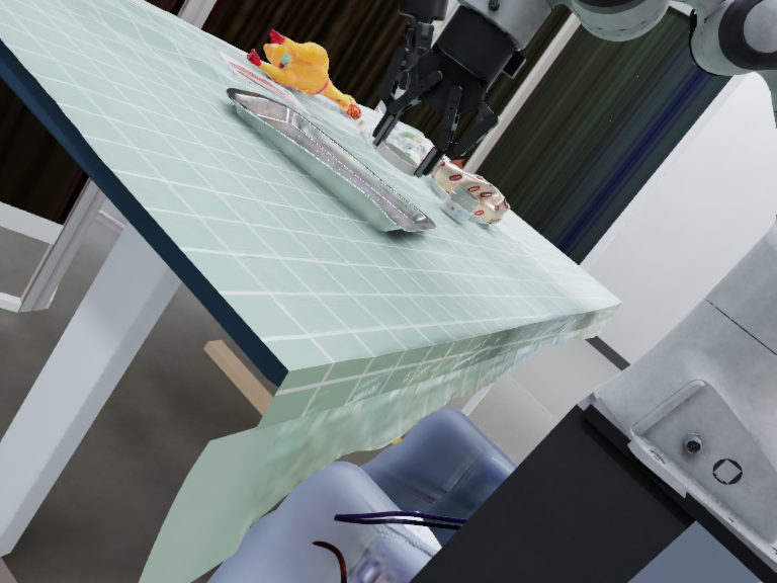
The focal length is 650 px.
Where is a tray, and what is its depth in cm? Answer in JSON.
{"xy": [276, 116], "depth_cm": 80.8}
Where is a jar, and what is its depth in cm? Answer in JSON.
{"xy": [458, 213], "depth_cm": 100.6}
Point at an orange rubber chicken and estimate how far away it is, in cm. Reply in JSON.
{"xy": [301, 64], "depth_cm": 105.2}
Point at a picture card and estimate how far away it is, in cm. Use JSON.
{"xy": [274, 88], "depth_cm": 97.9}
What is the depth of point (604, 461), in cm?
61.1
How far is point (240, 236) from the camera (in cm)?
44.2
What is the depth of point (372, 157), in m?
1.023
